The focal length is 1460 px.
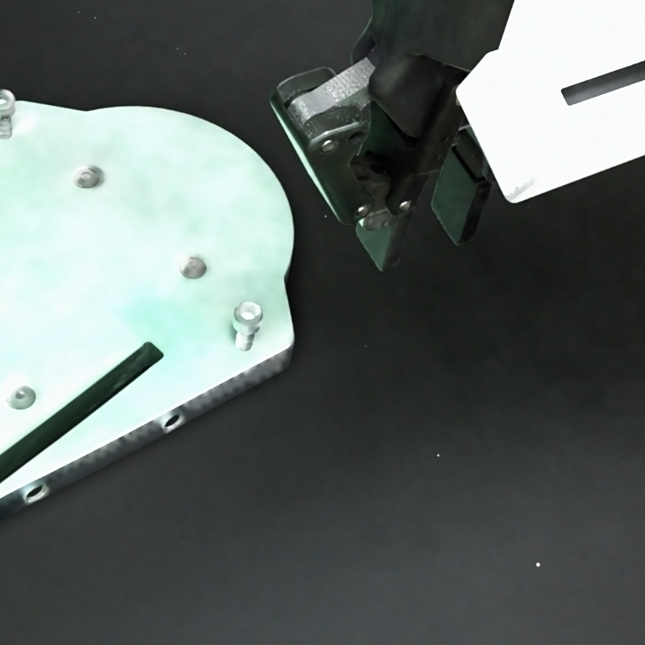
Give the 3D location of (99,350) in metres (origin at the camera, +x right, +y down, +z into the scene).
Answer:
(-0.097, 0.012, 0.636)

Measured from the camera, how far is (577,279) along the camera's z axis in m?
0.717

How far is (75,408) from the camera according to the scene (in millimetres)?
629

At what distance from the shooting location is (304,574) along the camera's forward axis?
0.612 metres

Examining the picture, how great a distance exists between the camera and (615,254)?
28.68 inches

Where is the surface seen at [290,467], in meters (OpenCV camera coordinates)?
(-0.014, 0.063, 0.639)

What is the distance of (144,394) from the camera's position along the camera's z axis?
0.627 m

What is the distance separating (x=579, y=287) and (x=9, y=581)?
0.306m

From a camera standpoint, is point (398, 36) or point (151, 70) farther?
point (151, 70)

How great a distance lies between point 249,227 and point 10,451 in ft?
0.512

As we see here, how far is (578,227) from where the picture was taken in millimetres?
735

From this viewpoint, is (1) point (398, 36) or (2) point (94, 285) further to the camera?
(2) point (94, 285)

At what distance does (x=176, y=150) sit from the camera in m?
0.704

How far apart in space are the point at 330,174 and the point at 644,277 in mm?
291

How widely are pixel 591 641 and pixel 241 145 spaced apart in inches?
11.27

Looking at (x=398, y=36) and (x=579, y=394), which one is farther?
(x=579, y=394)

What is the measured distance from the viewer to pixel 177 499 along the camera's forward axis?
0.624m

